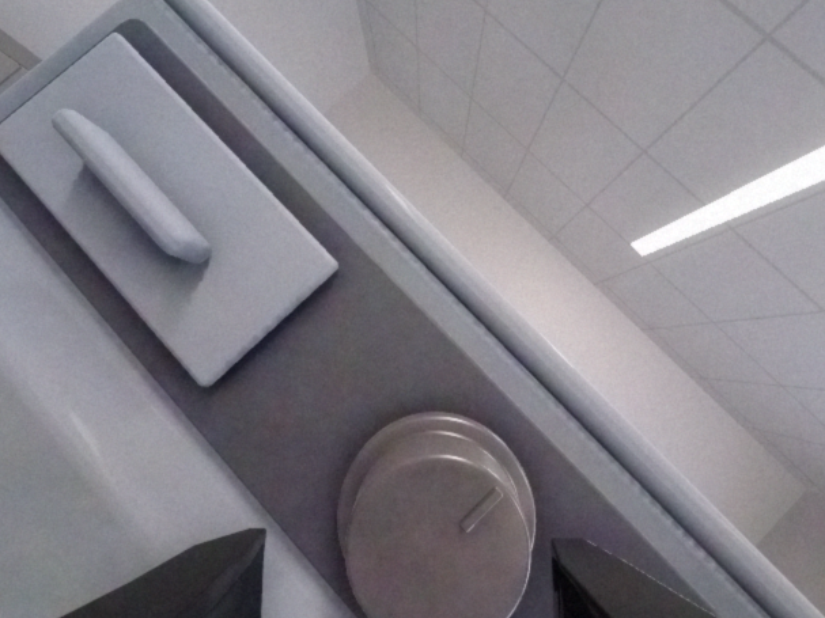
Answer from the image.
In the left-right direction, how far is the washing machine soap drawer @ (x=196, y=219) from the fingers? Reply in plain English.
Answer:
The left/right gap between the gripper fingers and the washing machine soap drawer @ (x=196, y=219) measures 0.060 m left.
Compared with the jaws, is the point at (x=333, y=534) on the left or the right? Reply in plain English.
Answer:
The point at (x=333, y=534) is positioned to the gripper's left.
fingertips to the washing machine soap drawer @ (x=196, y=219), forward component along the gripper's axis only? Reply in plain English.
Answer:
The along-axis distance from the fingertips to the washing machine soap drawer @ (x=196, y=219) works out to 0.015 m.
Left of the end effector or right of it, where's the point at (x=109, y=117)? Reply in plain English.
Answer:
To line up with the point at (x=109, y=117), the gripper must shift left.
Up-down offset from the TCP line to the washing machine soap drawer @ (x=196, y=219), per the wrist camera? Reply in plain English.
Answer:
According to the wrist camera, the washing machine soap drawer @ (x=196, y=219) sits relative to the claw's center line at 0.082 m up.
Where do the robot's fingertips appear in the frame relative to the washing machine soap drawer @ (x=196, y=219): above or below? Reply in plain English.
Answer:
The robot's fingertips appear below the washing machine soap drawer @ (x=196, y=219) in the frame.
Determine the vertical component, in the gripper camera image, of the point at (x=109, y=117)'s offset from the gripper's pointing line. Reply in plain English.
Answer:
The end-effector-frame vertical offset from the gripper line to the point at (x=109, y=117) comes out to 0.112 m up.
